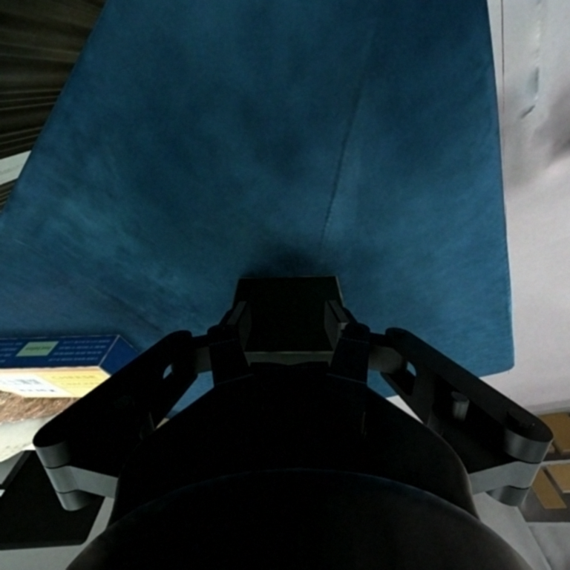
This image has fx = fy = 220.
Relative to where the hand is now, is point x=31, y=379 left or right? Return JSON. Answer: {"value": "left"}
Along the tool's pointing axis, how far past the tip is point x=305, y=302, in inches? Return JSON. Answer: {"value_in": 1.8}
